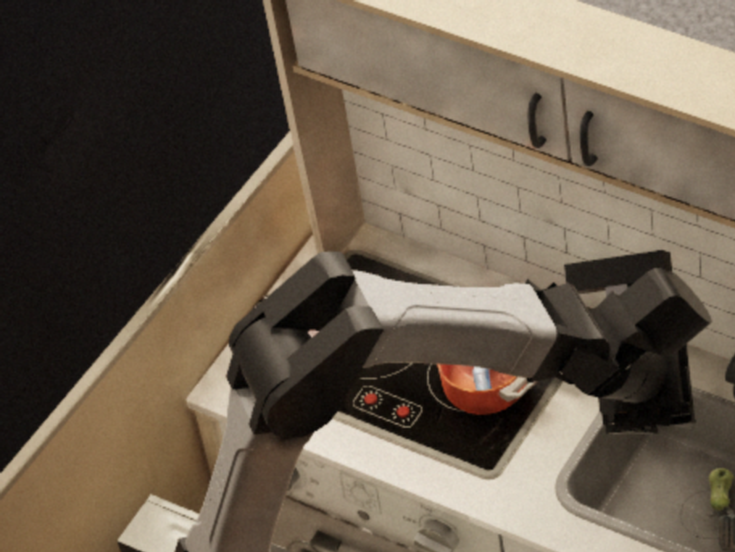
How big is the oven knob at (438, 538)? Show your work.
Real span ≈ 3.8 cm
Opposite edges: (419, 528), (455, 548)
Apparent span = √((455 - 419)² + (548 - 528)²) = 41 px
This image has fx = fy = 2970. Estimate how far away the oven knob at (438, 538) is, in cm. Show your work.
Distance from the camera = focal length × real span / apparent span = 2970 × 3.8 / 41 = 275.3 cm
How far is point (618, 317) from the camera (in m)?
2.49
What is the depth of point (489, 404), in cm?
275.2
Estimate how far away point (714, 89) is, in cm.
244.1
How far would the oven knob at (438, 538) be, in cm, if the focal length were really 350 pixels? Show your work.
Distance from the camera = focal length × real span / apparent span = 350 × 3.8 / 41 = 32.4 cm
